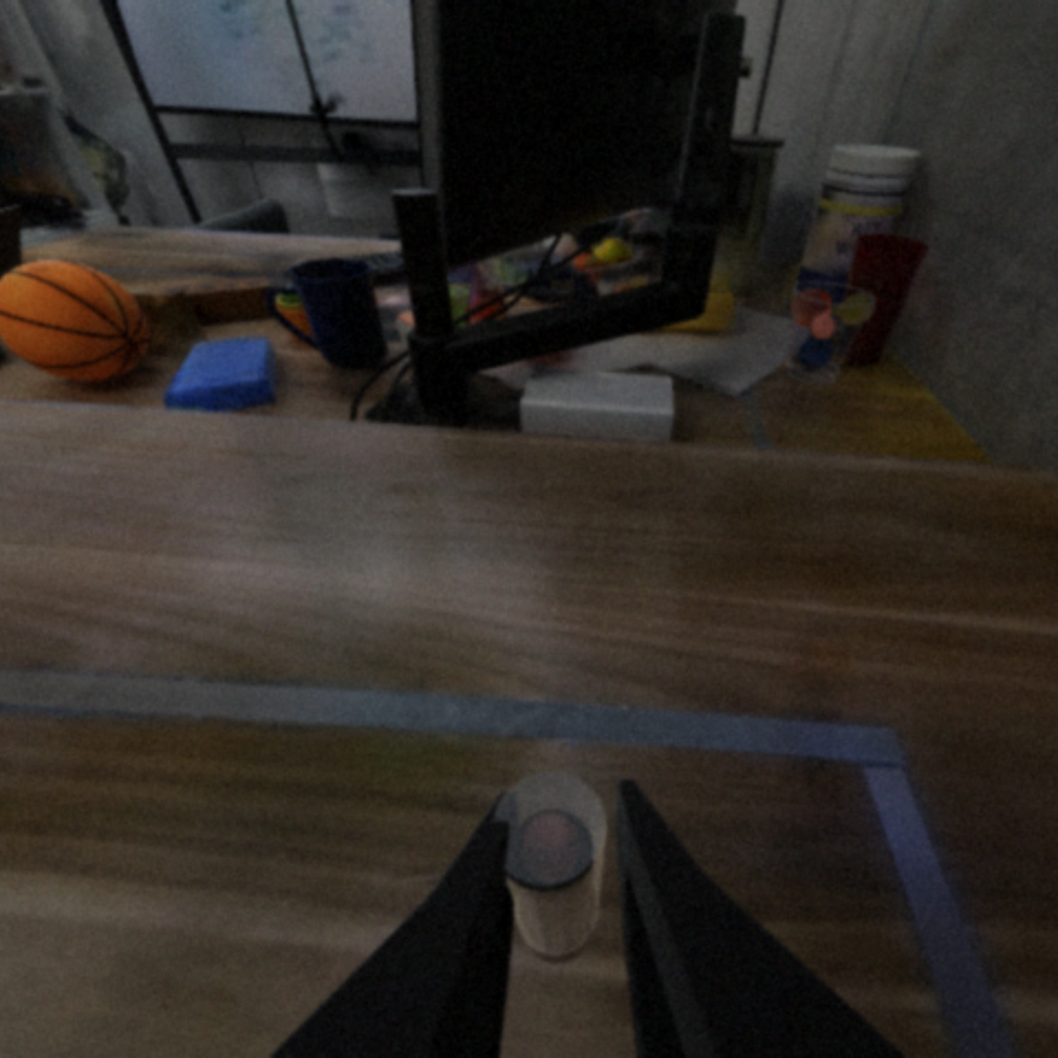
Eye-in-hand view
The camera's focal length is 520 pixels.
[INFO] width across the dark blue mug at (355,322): 0.113 meters
